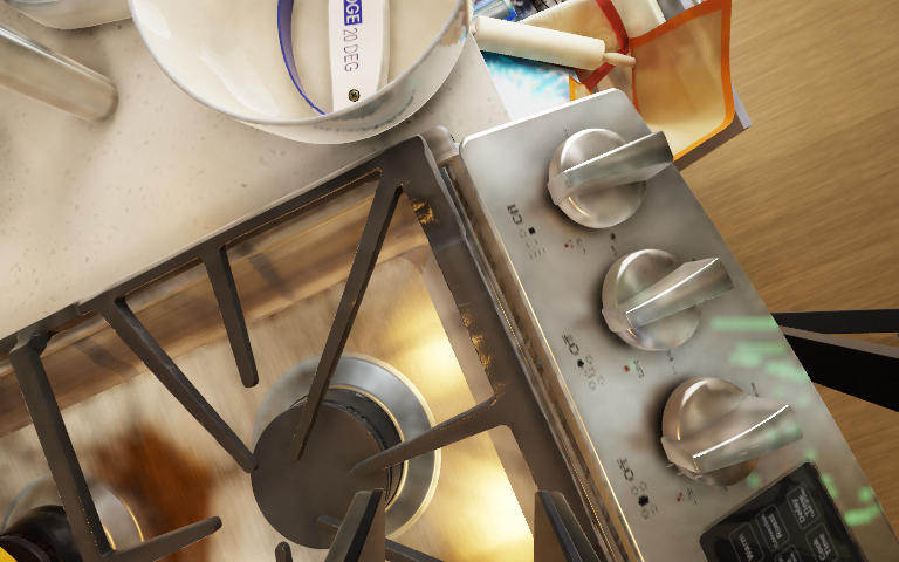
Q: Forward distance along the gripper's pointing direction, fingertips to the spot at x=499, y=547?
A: 7.2 in
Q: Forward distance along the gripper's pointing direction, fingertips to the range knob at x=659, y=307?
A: 3.5 in
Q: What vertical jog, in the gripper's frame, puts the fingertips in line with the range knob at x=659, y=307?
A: 1.9 in up
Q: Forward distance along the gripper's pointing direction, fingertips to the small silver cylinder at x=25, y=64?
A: 5.0 in
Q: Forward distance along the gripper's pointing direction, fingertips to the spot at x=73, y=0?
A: 6.2 in
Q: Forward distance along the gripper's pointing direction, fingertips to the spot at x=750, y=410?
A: 4.0 in
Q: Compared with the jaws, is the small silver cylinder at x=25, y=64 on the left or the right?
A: Left
